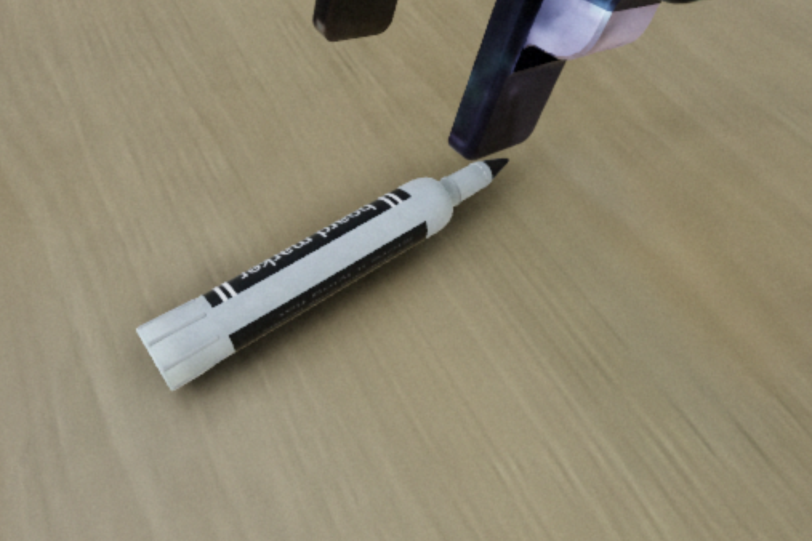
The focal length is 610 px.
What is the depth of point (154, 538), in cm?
13.9
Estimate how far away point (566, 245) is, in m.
0.184
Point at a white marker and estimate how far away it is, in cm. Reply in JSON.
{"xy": [422, 202], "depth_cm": 17.2}
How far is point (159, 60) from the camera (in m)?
0.237
